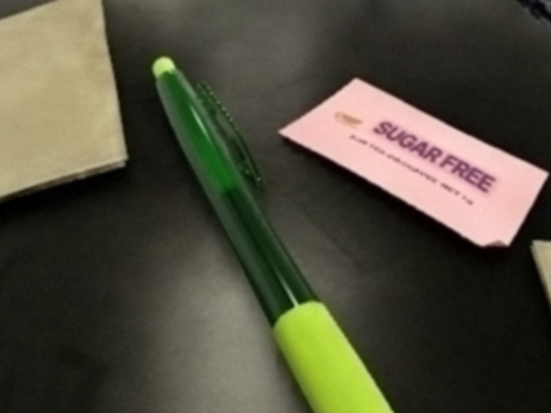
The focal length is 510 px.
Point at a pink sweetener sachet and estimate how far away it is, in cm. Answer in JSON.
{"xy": [398, 134], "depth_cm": 12.8}
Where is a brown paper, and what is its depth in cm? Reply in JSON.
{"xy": [54, 100], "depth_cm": 12.6}
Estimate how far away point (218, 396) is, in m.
0.083
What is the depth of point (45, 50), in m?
0.143
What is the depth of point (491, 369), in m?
0.092
